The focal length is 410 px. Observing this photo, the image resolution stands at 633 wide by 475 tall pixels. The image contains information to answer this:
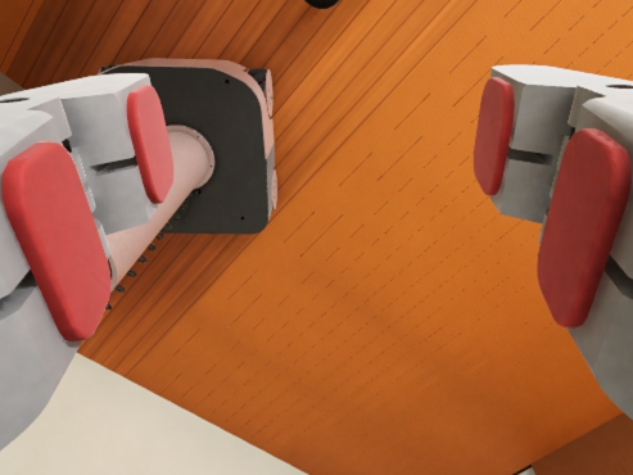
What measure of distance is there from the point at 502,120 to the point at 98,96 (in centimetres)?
9.8

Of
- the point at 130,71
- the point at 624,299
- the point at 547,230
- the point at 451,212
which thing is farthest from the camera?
the point at 451,212

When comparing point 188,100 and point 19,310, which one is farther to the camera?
point 188,100

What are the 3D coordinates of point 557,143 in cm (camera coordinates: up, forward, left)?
(2.3, 9.6, -5.8)

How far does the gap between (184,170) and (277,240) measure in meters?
0.634

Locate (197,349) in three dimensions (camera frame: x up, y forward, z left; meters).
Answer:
(-0.512, 1.894, 0.538)

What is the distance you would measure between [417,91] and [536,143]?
135.2cm

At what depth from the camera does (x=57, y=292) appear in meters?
0.062

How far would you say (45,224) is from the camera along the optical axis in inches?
2.39

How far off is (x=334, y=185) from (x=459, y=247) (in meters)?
0.560

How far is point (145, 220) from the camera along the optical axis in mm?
115

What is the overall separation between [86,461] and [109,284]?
1971mm

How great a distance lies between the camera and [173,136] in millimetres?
1131

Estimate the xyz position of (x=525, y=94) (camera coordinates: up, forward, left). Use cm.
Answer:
(3.4, 9.7, -5.0)

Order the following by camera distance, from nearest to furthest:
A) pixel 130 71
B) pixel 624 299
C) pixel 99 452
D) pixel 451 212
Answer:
1. pixel 624 299
2. pixel 130 71
3. pixel 451 212
4. pixel 99 452

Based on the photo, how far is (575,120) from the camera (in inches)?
3.26

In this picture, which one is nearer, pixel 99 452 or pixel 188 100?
pixel 188 100

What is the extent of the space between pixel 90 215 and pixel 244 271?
1636mm

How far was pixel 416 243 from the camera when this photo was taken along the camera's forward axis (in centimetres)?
160.4

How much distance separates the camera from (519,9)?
1221 millimetres

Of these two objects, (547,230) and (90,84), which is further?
(90,84)

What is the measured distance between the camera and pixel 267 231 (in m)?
1.600

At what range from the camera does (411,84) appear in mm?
1331
